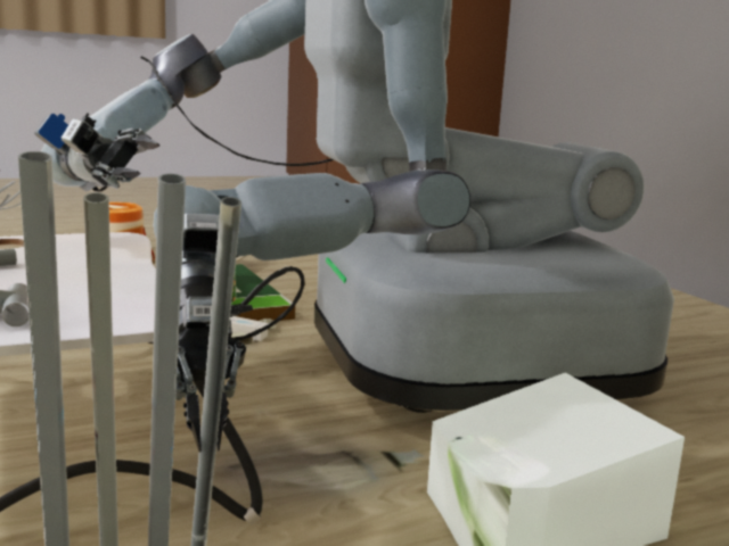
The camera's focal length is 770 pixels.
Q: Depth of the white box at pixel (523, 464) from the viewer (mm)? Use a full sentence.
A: The white box at pixel (523, 464) has a depth from the camera of 949 millimeters.
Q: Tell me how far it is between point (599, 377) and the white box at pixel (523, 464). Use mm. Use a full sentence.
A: Measured point to point, point (599, 377) and the white box at pixel (523, 464) are 411 millimeters apart.
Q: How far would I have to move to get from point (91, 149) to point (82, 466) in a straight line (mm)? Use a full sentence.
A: The segment joining point (91, 149) and point (82, 466) has a length of 535 millimeters.
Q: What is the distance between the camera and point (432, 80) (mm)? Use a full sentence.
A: From the lens, point (432, 80) is about 1096 millimeters away.
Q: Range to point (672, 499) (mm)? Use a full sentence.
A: The range from the camera to point (672, 499) is 1002 millimeters.
